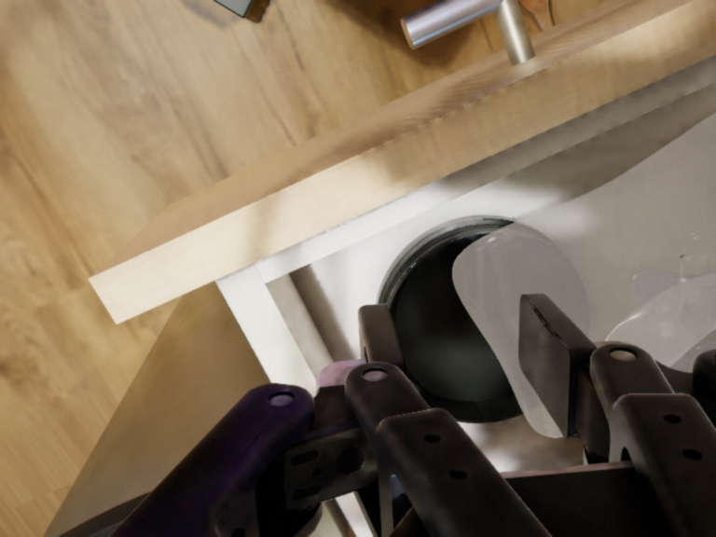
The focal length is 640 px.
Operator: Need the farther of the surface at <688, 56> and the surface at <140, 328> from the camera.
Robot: The surface at <140, 328>
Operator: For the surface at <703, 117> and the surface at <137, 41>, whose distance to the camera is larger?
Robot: The surface at <137, 41>
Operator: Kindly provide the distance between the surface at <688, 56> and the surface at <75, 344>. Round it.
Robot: About 1.07 m
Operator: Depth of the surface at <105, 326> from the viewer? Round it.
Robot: About 1.08 m
